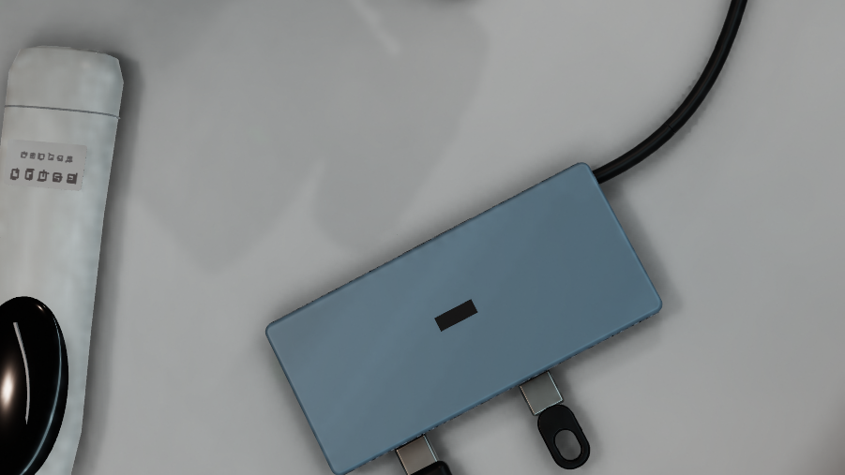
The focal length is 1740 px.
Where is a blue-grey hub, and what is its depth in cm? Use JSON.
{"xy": [375, 371], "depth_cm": 58.4}
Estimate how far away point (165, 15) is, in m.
0.634
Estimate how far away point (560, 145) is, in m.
0.606
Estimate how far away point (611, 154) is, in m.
0.603
